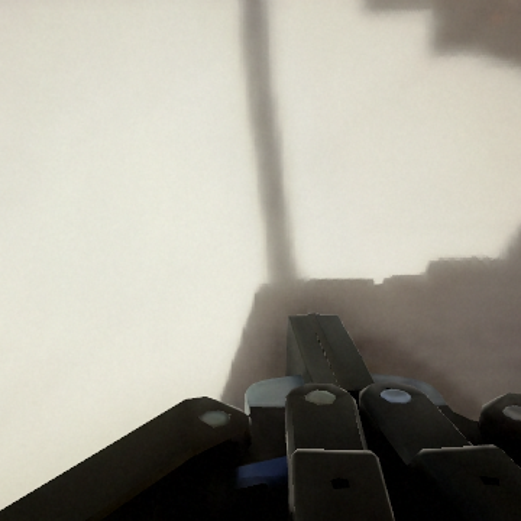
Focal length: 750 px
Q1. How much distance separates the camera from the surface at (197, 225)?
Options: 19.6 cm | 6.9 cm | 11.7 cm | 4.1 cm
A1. 19.6 cm

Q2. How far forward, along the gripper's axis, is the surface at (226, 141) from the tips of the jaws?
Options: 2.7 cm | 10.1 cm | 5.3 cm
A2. 5.3 cm

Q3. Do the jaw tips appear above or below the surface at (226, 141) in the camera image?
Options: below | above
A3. below

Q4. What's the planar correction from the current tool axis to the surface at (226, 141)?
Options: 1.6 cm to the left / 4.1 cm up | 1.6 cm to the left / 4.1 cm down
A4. 1.6 cm to the left / 4.1 cm up

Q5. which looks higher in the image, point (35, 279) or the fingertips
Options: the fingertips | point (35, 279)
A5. point (35, 279)

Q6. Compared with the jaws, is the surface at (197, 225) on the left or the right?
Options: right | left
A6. left

